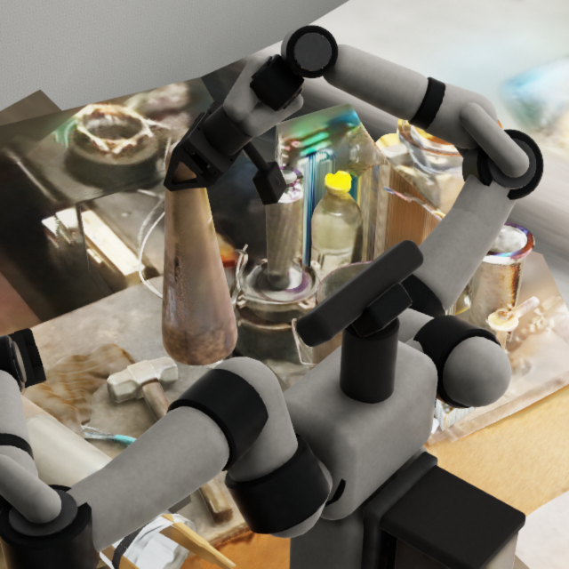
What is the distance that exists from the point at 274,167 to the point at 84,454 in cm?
44.8

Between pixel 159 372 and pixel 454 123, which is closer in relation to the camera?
pixel 454 123

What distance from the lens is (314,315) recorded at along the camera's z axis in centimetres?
159.0

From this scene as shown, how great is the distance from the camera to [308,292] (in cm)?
238.3

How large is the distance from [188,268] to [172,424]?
0.585 meters

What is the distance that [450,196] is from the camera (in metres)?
2.381

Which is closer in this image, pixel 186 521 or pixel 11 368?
pixel 11 368

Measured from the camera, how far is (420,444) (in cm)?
180.2

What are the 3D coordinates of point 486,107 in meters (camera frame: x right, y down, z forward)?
(0.250, -0.219, 1.954)

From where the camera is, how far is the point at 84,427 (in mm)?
2283

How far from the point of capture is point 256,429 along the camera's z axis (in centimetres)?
158.7

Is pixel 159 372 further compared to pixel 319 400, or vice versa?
pixel 159 372

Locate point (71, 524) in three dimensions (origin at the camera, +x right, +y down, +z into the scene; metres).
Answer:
(-0.195, 0.220, 1.446)

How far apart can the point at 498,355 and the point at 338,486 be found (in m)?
0.241

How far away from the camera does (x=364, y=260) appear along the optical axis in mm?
2510

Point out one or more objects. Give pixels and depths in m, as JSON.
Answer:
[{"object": "sledgehammer", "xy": [134, 380], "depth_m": 2.319}, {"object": "brown tapered cone", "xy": [190, 336], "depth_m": 2.157}]

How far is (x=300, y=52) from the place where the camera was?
190.7cm

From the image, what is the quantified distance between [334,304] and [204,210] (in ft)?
1.685
